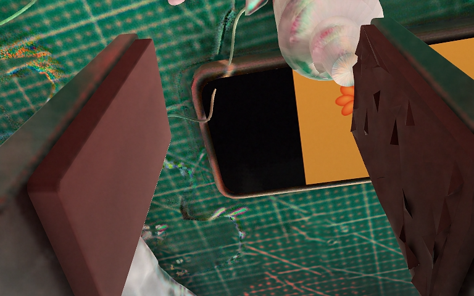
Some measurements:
fingertips to the pale leaf near (251, 4) under 5 in? (Y/N) Y
What is the depth value of the spot at (286, 150), in inches? Digits only. 7.7
Is the spot at (283, 66) left or right of the robot hand? right
Relative to where the hand is now, is the spot at (286, 150) left or right? right
